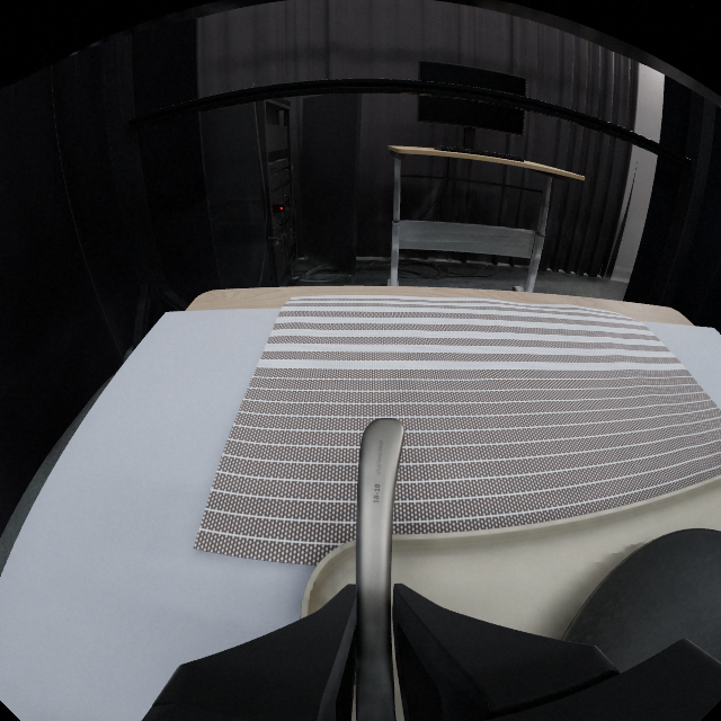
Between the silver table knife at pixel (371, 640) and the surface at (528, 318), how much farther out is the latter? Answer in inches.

Roughly 9.9 inches.

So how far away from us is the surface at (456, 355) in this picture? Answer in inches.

Roughly 10.9 inches.

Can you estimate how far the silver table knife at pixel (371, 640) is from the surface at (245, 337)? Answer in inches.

Roughly 10.7 inches.

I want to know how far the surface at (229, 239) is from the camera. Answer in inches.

Roughly 55.3 inches.

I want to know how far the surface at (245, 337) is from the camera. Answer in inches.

Roughly 11.9 inches.

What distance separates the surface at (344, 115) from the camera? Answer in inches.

Roughly 53.2 inches.

